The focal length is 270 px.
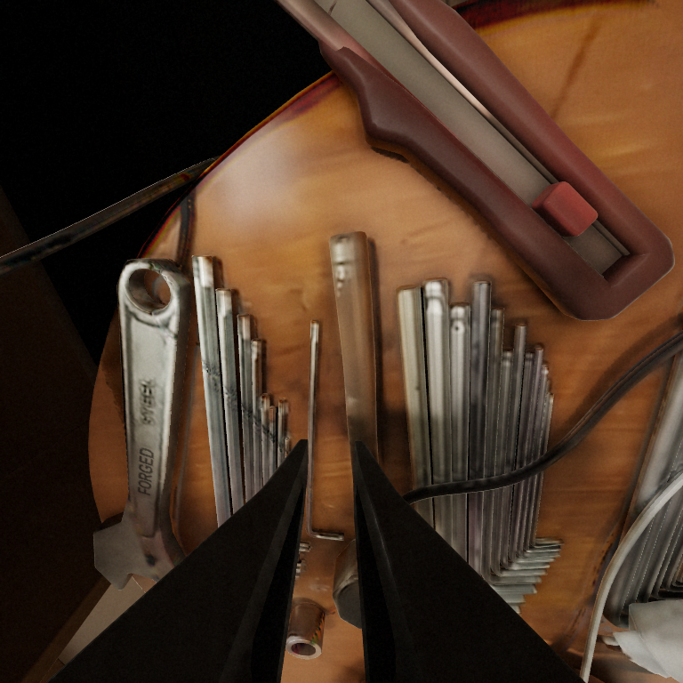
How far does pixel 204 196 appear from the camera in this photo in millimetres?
109

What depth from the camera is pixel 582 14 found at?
83mm

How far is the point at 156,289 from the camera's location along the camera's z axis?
124mm

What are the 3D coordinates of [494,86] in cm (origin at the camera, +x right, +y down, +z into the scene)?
(4.5, -7.4, 7.9)

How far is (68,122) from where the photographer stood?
1.400 feet

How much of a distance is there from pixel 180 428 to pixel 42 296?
0.615 metres

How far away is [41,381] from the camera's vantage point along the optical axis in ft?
1.630

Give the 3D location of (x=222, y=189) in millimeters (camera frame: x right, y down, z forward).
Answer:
(-47, -60, 107)

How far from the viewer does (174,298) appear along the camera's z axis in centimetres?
11.3

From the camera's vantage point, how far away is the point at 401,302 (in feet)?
0.358

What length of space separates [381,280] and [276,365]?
6.5cm

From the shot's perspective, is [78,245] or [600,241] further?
[78,245]

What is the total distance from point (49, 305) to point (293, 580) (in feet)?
2.474

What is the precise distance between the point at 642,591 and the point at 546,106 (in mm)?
271

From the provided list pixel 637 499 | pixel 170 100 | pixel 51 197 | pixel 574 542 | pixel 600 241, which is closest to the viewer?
pixel 600 241

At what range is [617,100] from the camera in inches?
3.53

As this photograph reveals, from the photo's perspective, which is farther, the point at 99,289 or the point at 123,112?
the point at 99,289

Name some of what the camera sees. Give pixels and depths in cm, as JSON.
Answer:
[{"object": "brownish metal rod", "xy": [347, 264], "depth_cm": 10.0}, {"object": "wrench", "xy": [149, 541], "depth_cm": 17.1}, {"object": "red utility knife", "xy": [600, 259], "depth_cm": 10.0}, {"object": "hex key", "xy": [335, 535], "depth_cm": 17.0}]
